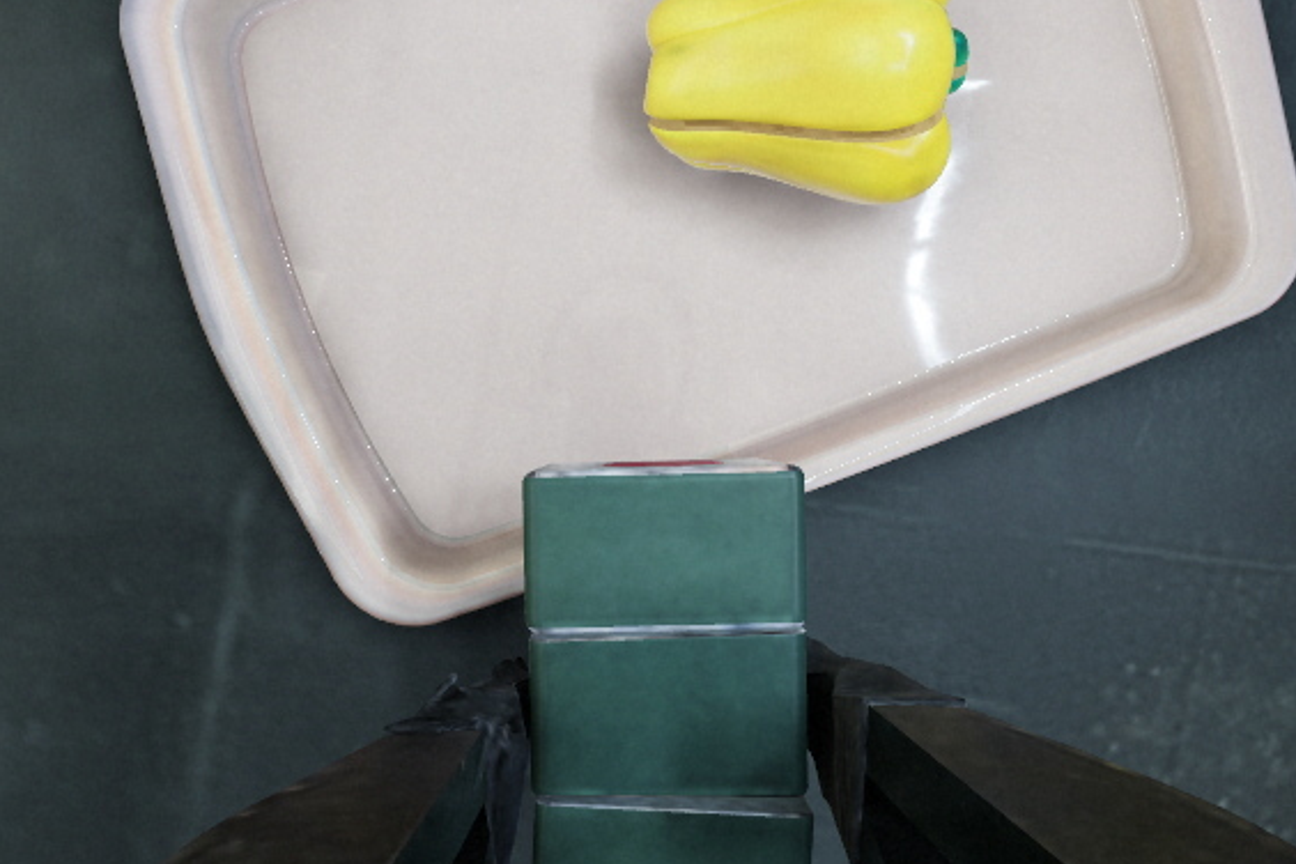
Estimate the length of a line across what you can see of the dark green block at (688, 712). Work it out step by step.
Real span ~ 3.6 cm
Opposite edges: (531, 715), (806, 711)
Span in pixels = sqrt((806 - 531)**2 + (715 - 711)**2) = 275 px
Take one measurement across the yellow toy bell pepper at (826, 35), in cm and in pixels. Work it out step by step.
Real span ~ 5.8 cm
Opposite edges: (646, 35), (964, 35)
Span in pixels = 964 - 646 = 318 px
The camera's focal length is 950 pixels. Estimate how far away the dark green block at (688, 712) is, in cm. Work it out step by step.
Distance from the camera = focal length * real span / span in pixels = 950 * 3.6 / 275 = 12.4 cm
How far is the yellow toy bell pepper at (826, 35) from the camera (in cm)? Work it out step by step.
Distance from the camera = focal length * real span / span in pixels = 950 * 5.8 / 318 = 17.3 cm
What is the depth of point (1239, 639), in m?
0.215
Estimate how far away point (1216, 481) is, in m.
0.213
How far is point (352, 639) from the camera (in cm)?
21.1
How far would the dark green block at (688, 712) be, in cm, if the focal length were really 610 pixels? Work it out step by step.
Distance from the camera = focal length * real span / span in pixels = 610 * 3.6 / 275 = 8.0 cm
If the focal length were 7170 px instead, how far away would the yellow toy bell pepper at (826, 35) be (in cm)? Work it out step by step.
Distance from the camera = focal length * real span / span in pixels = 7170 * 5.8 / 318 = 130.8 cm
